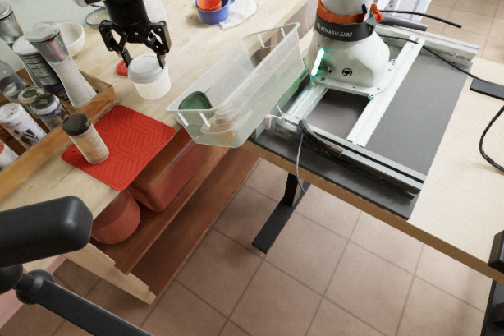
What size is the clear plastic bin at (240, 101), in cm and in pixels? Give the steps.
Actual size ≈ 34.1 cm
Edges: (191, 137), (298, 38)
Size in pixels = √((298 − 191)² + (137 − 38)²) = 146 px
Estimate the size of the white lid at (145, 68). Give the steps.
Actual size ≈ 8.8 cm
Edges: (128, 68), (167, 68)
Size in pixels = 167 − 128 = 39 px
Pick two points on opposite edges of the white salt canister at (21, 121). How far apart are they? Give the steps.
Actual size ≈ 4.9 cm
Edges: (9, 132), (29, 115)
Size in pixels = √((29 − 9)² + (132 − 115)²) = 26 px
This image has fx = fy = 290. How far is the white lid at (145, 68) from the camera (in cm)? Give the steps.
Distance = focal length × actual size ÷ size in pixels = 290 × 8.8 ÷ 39 = 65.4 cm
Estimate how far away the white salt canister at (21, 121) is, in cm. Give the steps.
Distance = focal length × actual size ÷ size in pixels = 290 × 4.9 ÷ 26 = 54.7 cm
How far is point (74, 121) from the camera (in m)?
0.544
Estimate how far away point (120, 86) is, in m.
0.759
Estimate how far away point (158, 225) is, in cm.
96.1
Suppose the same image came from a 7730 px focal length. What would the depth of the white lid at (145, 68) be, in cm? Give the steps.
Distance = focal length × actual size ÷ size in pixels = 7730 × 8.8 ÷ 39 = 1744.2 cm
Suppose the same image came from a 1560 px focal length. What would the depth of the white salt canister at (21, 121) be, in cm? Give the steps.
Distance = focal length × actual size ÷ size in pixels = 1560 × 4.9 ÷ 26 = 294.0 cm
